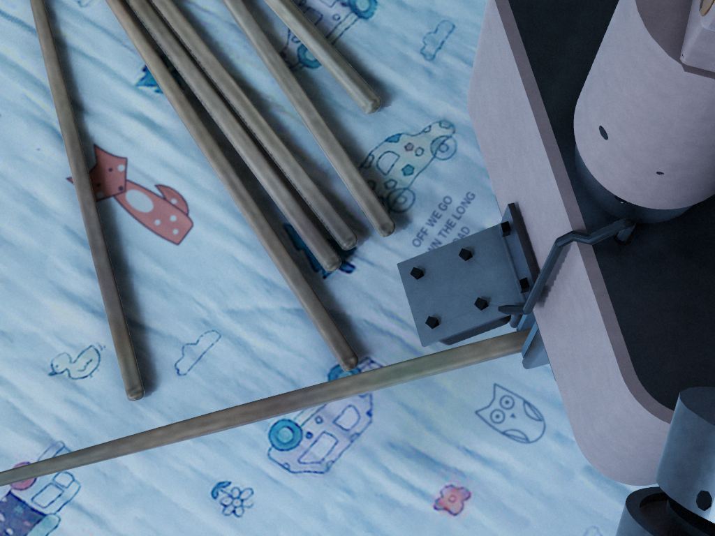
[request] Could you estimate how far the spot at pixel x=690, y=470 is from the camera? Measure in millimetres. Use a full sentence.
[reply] The z-distance from the camera to the spot at pixel x=690, y=470 is 369 millimeters.
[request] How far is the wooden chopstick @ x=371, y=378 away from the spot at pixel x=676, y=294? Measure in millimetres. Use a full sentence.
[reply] The wooden chopstick @ x=371, y=378 and the spot at pixel x=676, y=294 sit about 178 millimeters from each other.
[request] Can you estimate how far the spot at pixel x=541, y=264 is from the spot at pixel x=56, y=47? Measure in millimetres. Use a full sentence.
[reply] Taking depth into account, the spot at pixel x=56, y=47 and the spot at pixel x=541, y=264 are 290 millimeters apart.
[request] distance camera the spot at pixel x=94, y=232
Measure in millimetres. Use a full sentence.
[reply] From the viewpoint of this photo, the spot at pixel x=94, y=232 is 716 millimeters away.
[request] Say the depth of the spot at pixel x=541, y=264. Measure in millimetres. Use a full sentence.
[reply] In this image, the depth of the spot at pixel x=541, y=264 is roughly 528 millimeters.
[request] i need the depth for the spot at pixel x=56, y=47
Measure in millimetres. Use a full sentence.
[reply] Along the camera's viewing axis, the spot at pixel x=56, y=47 is 743 millimeters out.
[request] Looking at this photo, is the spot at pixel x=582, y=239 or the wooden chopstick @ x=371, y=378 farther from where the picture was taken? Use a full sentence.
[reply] Between the spot at pixel x=582, y=239 and the wooden chopstick @ x=371, y=378, the object deeper in the scene is the wooden chopstick @ x=371, y=378.
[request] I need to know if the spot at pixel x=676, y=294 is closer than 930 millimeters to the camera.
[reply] yep
